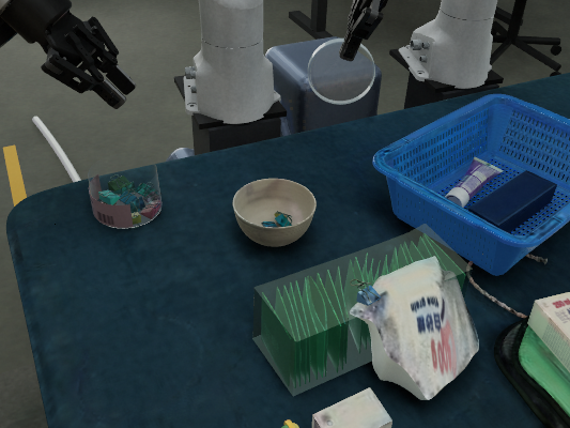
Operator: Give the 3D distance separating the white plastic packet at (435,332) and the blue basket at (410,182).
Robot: Around 24.5 cm.
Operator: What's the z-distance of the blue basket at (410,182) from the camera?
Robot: Around 87.3 cm.
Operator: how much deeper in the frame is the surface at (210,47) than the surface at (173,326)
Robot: Around 32.9 cm.
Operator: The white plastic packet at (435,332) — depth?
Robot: Around 70.1 cm.
